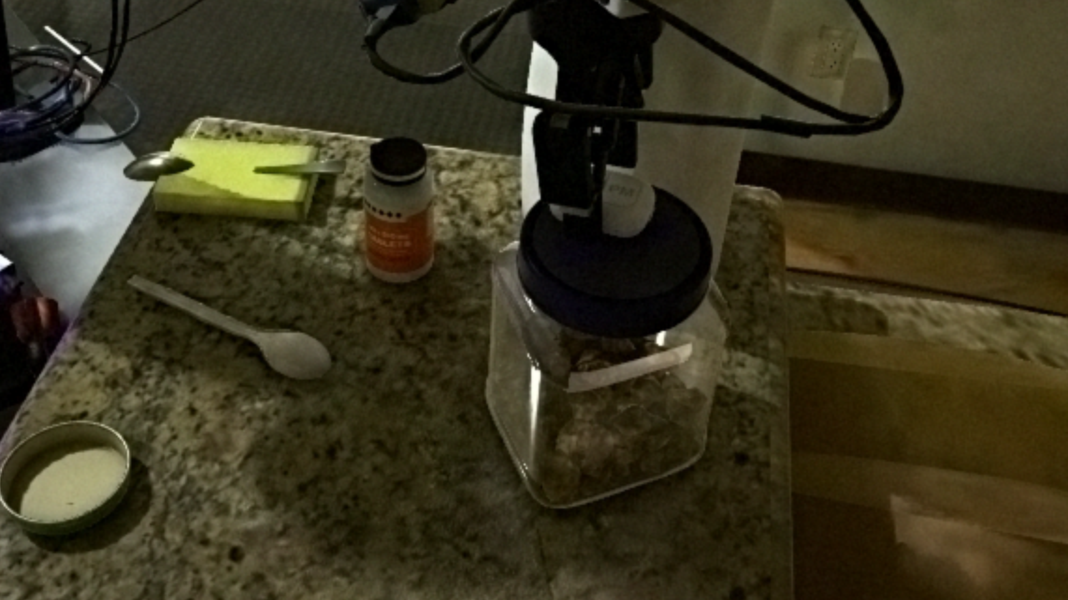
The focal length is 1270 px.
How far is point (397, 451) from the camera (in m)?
0.821
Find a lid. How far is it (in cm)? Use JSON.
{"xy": [45, 494], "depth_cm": 76.8}
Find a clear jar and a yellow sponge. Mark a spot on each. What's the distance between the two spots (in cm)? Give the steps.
Clear jar: at (605, 410), depth: about 74.6 cm
Yellow sponge: at (223, 174), depth: about 98.7 cm
Difference in the image plane: about 32.7 cm
Depth difference = 98.7 - 74.6 = 24.1 cm
Straight-line distance = sqrt(difference in the image plane^2 + depth difference^2) = sqrt(32.7^2 + 24.1^2) = 40.6 cm
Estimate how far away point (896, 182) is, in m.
2.534
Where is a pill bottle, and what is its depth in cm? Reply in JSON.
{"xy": [389, 251], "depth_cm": 91.8}
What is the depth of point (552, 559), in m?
0.770
